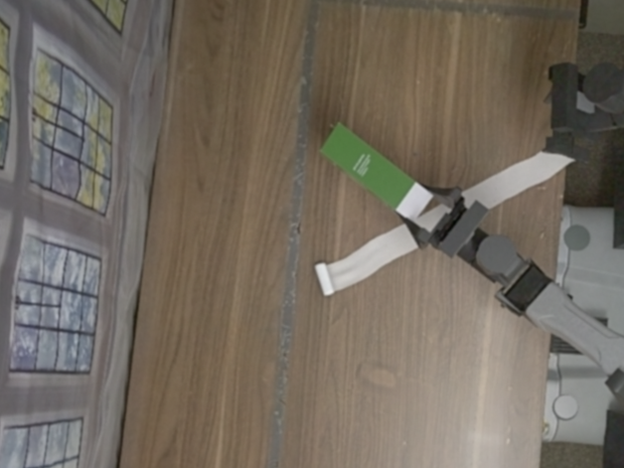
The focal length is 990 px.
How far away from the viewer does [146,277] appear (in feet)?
5.848

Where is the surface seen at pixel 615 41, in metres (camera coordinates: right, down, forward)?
(0.805, -0.510, 2.621)

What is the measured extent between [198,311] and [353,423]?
33.7 centimetres

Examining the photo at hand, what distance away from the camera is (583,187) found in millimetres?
2584

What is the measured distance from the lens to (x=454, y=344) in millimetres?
1723

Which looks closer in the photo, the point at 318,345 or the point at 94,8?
the point at 94,8

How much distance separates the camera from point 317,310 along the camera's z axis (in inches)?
68.90

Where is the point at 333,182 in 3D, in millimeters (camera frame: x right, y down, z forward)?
(39, -91, 1773)

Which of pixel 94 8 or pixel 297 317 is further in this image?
pixel 297 317

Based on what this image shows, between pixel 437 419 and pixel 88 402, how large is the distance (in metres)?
0.601

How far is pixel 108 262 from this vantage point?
1521 millimetres

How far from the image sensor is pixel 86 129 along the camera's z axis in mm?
1386

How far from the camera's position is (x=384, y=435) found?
5.629 ft

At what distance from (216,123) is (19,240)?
2.153ft

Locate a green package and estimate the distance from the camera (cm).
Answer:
(351, 154), 159.8 cm

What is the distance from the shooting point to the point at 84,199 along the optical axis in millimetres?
1397

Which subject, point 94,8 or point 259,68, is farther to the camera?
point 259,68

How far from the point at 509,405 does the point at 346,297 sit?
341mm
